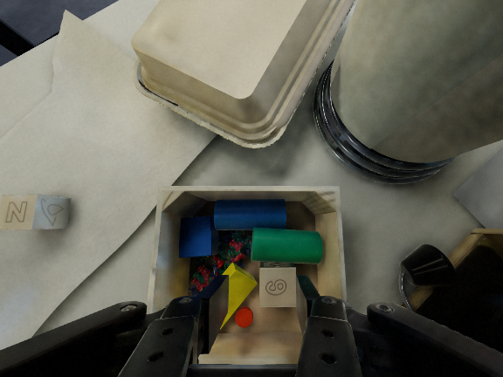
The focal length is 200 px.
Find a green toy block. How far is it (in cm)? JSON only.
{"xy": [305, 243], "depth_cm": 15.9}
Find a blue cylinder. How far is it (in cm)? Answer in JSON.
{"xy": [247, 210], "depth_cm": 16.6}
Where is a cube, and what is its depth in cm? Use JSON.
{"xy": [25, 209], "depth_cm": 16.5}
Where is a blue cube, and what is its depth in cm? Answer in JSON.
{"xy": [196, 229], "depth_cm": 16.6}
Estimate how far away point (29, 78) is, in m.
0.222
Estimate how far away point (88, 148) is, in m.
0.208
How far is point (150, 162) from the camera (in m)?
0.206
